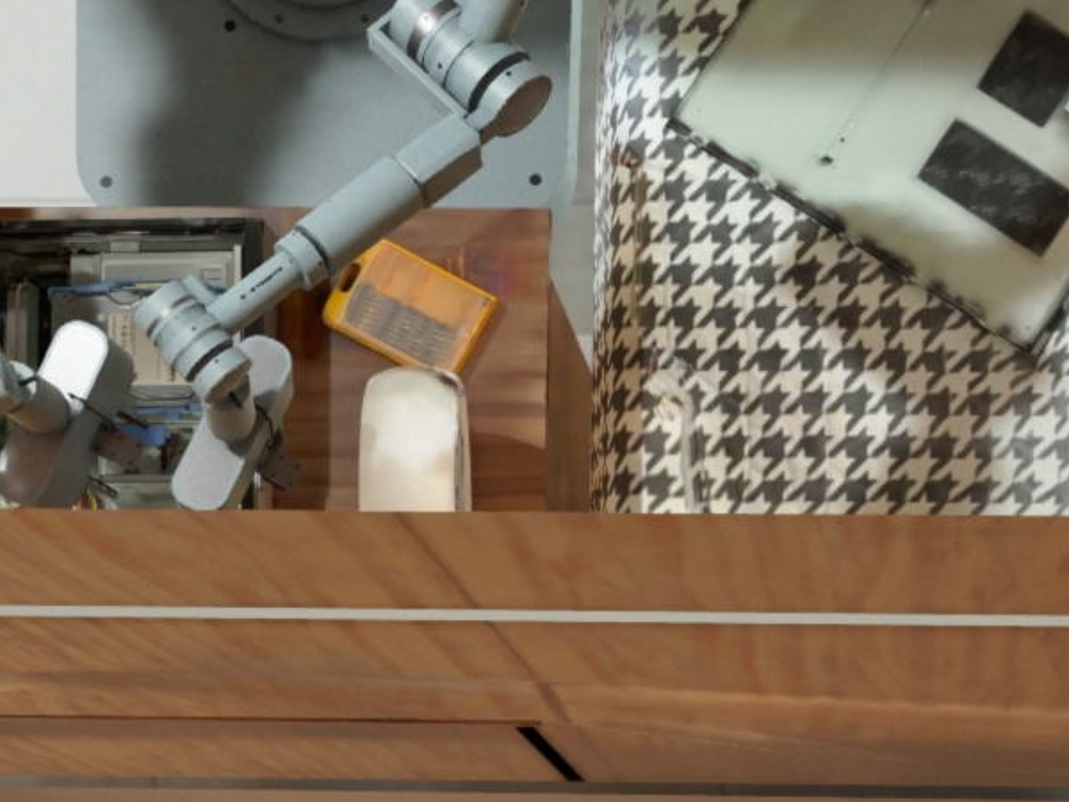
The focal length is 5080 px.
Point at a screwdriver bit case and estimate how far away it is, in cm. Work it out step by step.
Position in the image: (449, 318)
Opposite edges: (342, 276), (473, 345)
Size in pixels = √((473 − 342)² + (345 − 276)²) = 148 px
True size ≈ 13.9 cm
Depth = focal length × true size / size in pixels = 5080 × 13.9 / 148 = 477.1 cm
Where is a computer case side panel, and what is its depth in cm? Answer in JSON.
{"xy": [882, 91], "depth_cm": 468.9}
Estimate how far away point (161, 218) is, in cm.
450.1
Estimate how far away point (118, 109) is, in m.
5.106
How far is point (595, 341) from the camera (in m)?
4.911
